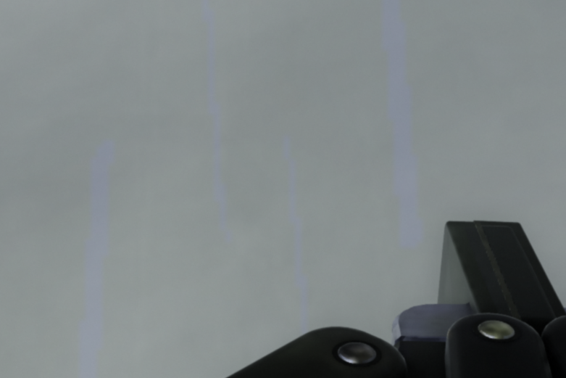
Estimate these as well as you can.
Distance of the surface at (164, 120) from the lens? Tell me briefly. Roughly 0.233 m from the viewpoint.
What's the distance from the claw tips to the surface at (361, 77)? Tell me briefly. 0.081 m.
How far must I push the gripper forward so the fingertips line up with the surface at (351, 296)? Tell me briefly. Still 0.040 m.
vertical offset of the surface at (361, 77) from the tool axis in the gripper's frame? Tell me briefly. You'd move 0.015 m up.
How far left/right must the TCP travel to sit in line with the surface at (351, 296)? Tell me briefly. That's 0.019 m to the left.
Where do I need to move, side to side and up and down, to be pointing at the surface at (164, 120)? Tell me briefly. It needs 0.062 m to the left and 0.008 m up.
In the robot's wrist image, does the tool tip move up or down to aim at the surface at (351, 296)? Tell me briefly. Nudge it down.
